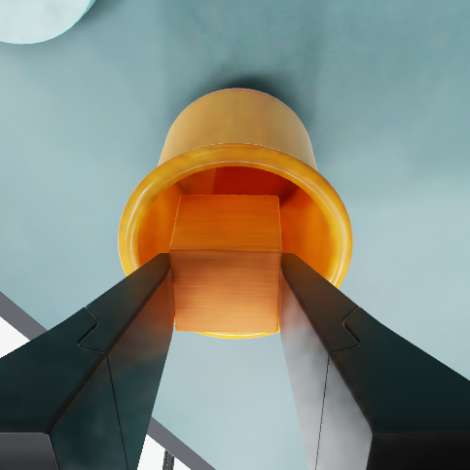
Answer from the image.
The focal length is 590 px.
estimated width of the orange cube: 2.5 cm
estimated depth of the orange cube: 13.3 cm
